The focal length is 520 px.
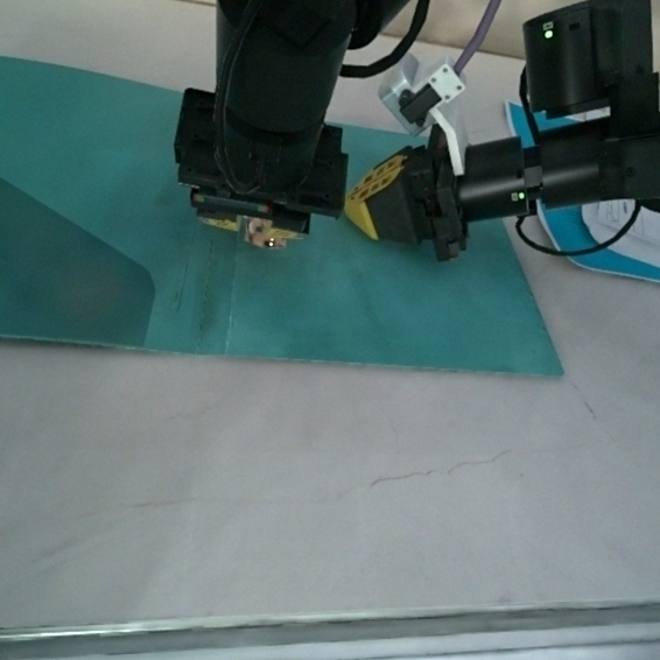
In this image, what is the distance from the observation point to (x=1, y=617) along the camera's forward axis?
0.227 m

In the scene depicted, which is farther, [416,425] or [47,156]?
[47,156]

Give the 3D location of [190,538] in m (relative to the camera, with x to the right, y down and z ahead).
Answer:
(-0.070, 0.105, 0.261)

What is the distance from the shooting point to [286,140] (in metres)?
0.261

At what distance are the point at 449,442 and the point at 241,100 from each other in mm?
226

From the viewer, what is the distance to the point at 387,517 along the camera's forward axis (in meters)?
0.285

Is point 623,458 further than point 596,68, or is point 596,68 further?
point 623,458

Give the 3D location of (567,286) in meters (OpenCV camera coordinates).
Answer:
(0.204, -0.038, 0.441)

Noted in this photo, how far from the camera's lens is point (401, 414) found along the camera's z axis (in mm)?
329

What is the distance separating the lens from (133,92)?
0.487m

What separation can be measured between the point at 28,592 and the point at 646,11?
1.496 ft

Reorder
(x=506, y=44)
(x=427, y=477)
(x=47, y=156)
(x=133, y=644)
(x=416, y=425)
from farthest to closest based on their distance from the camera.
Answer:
1. (x=506, y=44)
2. (x=47, y=156)
3. (x=416, y=425)
4. (x=427, y=477)
5. (x=133, y=644)

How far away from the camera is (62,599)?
0.771ft

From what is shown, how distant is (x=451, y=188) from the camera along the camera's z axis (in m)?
0.356

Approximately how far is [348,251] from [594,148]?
7.30 inches

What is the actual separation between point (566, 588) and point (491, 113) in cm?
53.5

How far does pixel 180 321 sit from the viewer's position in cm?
34.1
